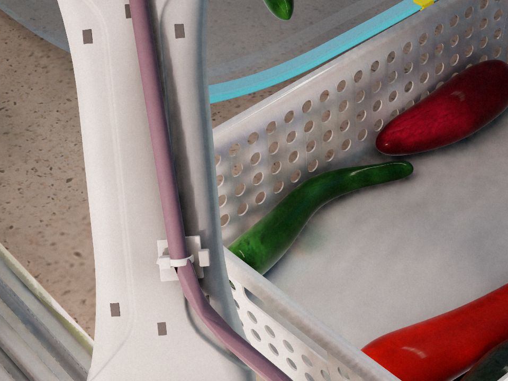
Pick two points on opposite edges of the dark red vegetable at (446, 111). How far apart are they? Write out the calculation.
Real size: about 3.7 cm
Edges: (433, 91), (464, 138)
Size in the image = sqrt((464 - 433)^2 + (138 - 91)^2) = 56 px
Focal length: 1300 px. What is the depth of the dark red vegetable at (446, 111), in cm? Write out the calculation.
Depth = focal length * real size / size in the image = 1300 * 3.7 / 56 = 85.9 cm
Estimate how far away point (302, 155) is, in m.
0.810
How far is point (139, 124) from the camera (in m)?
0.472
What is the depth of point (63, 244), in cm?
80.9
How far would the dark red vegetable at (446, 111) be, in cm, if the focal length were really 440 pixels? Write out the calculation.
Depth = focal length * real size / size in the image = 440 * 3.7 / 56 = 29.1 cm
